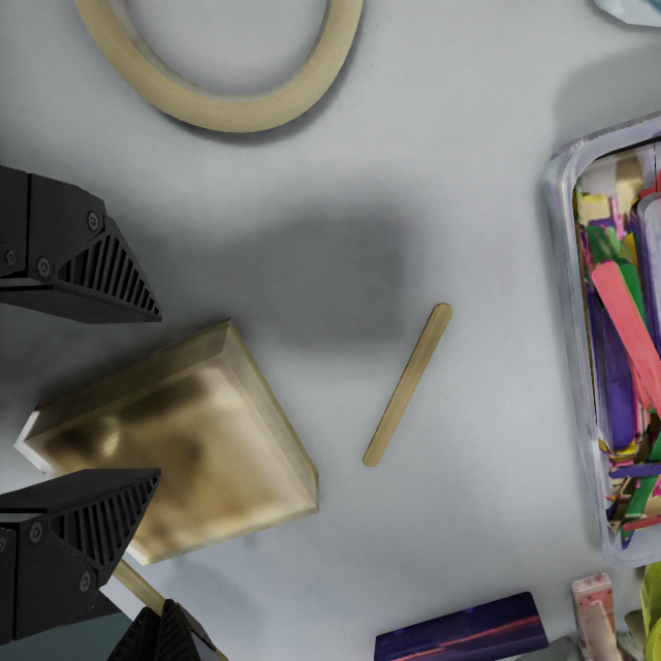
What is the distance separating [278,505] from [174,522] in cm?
5.6

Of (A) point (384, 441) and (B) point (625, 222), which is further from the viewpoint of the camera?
(A) point (384, 441)

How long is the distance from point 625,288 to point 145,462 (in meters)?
0.224

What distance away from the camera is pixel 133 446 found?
0.894 feet

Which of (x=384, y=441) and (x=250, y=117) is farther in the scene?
(x=384, y=441)

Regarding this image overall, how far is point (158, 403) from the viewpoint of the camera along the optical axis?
0.259 meters

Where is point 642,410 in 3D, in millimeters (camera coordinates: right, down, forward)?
(144, 37, 264)

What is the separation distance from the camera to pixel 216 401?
26.0 cm

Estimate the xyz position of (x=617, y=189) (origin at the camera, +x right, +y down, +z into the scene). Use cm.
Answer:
(10.3, -5.1, 20.7)

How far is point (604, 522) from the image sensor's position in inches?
12.02

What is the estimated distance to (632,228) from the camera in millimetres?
213

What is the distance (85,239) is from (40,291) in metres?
0.020

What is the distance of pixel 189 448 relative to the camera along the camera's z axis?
0.903ft

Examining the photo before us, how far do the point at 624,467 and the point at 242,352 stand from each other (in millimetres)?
184

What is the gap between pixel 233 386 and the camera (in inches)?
10.10

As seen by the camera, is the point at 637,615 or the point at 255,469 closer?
the point at 255,469

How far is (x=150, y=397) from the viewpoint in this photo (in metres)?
0.257
